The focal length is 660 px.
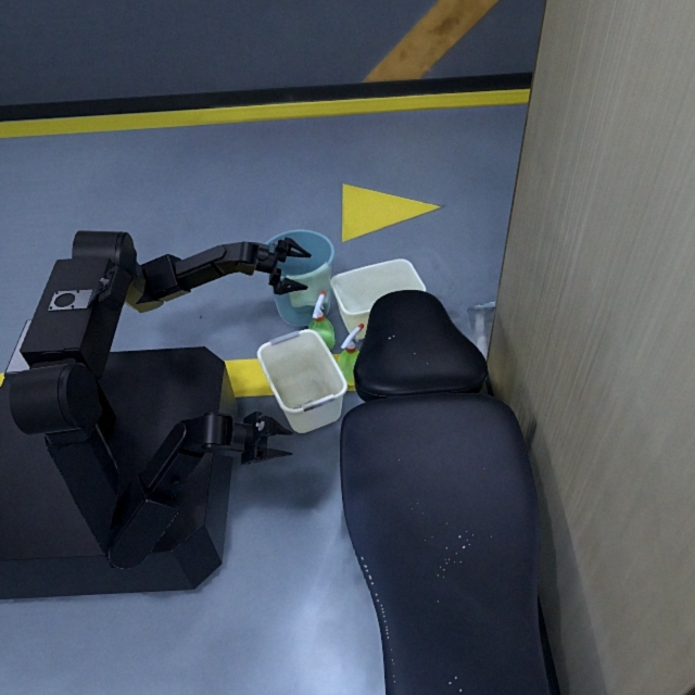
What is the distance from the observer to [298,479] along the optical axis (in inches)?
71.12

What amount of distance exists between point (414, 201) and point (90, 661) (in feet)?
6.336

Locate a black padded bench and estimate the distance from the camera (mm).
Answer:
(445, 620), 1097 mm

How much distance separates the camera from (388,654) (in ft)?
3.511

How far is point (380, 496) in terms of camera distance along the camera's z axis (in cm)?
125.9

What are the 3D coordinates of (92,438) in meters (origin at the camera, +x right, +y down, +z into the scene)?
(-0.475, 0.169, 1.221)

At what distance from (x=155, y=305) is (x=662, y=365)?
4.540 ft

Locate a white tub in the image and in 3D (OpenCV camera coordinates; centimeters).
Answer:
(288, 376), at (-17.7, 8.6, 195.8)

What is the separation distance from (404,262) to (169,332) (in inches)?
32.39

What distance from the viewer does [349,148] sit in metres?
2.927

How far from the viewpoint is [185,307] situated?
228.9 cm

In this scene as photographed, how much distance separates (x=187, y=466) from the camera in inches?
53.25

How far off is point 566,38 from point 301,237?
47.09 inches

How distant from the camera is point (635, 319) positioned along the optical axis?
2.897 feet

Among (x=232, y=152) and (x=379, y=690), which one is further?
(x=232, y=152)

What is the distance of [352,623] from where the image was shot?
1.539 metres

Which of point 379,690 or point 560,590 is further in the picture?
point 379,690

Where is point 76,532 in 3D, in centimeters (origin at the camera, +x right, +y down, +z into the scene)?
(-60.8, 41.5, 146.9)

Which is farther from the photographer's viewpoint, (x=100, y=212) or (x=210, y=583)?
(x=100, y=212)
